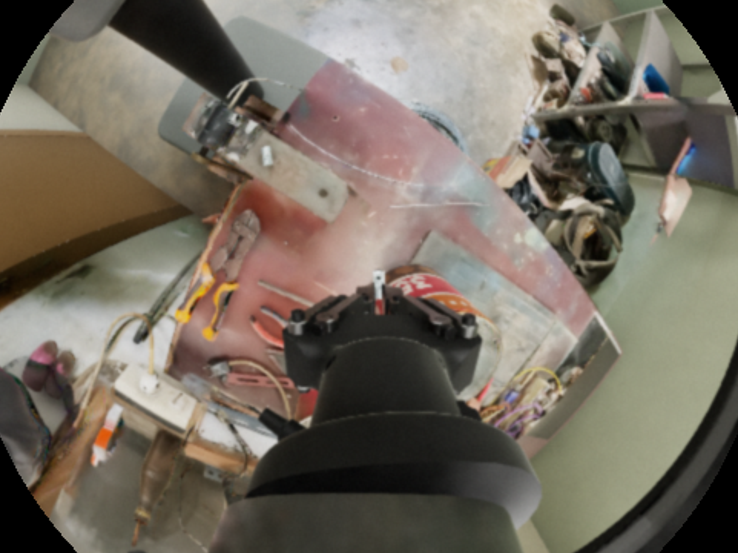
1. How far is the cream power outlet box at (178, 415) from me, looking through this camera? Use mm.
I'd say 321 millimeters.
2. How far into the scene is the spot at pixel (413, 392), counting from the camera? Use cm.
It's about 6.4 centimeters away.
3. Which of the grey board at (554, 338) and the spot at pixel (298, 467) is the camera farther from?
My answer is the grey board at (554, 338).
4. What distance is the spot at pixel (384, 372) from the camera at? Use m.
I'd say 0.073 meters.
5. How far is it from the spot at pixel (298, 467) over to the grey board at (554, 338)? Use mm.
About 682 millimeters, straight-line.
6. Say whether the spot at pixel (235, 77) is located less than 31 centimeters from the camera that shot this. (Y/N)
N.
